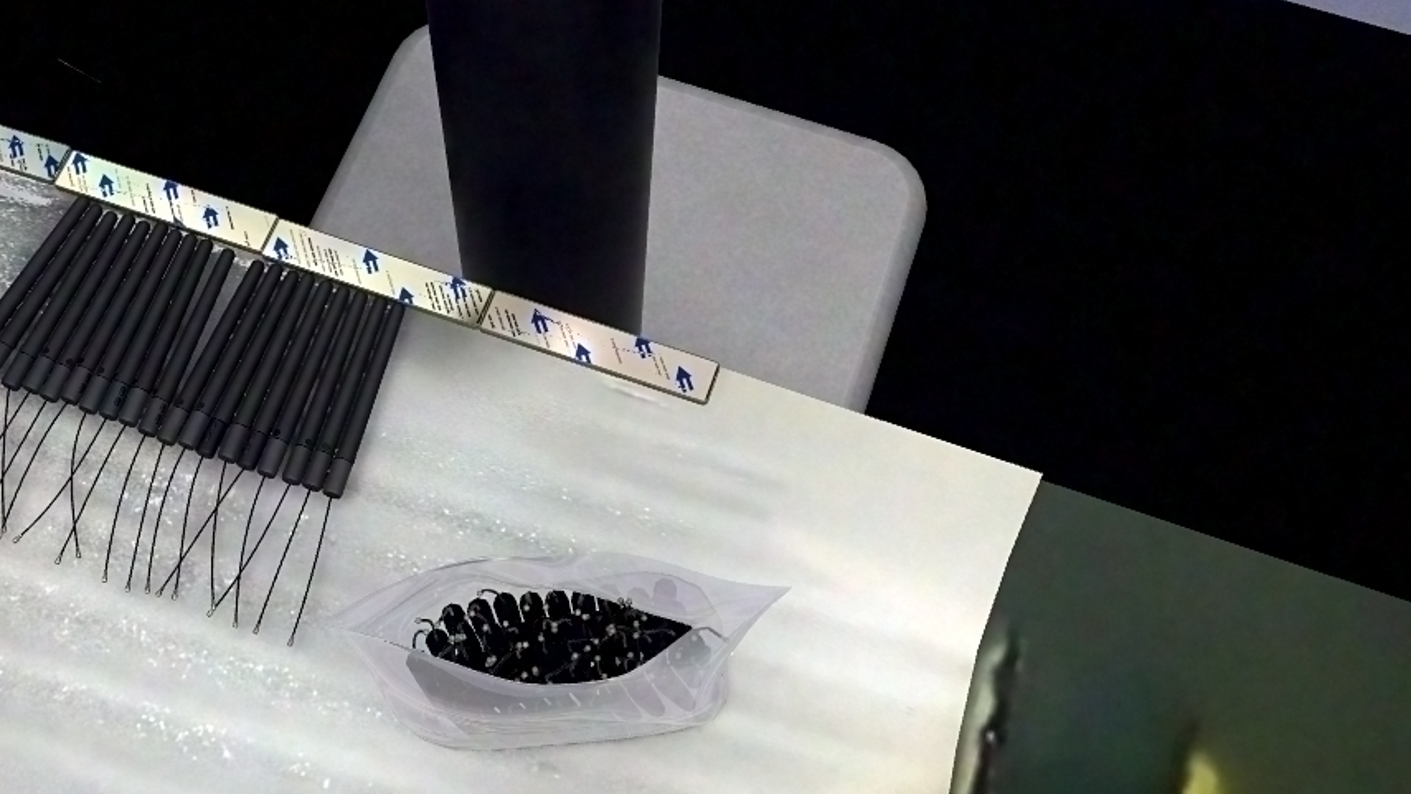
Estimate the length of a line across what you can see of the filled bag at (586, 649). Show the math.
Real span ≈ 13.0 cm
Edge pixels: (359, 658), (739, 643)
Apparent span = √((739 − 359)² + (658 − 643)²) = 380 px
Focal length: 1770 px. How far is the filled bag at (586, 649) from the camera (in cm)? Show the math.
Depth = focal length × real span / apparent span = 1770 × 13.0 / 380 = 60.6 cm
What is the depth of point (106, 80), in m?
1.463
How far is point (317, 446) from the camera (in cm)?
81.7
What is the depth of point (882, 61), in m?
1.824
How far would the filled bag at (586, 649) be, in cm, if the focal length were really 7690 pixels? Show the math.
Depth = focal length × real span / apparent span = 7690 × 13.0 / 380 = 263.1 cm
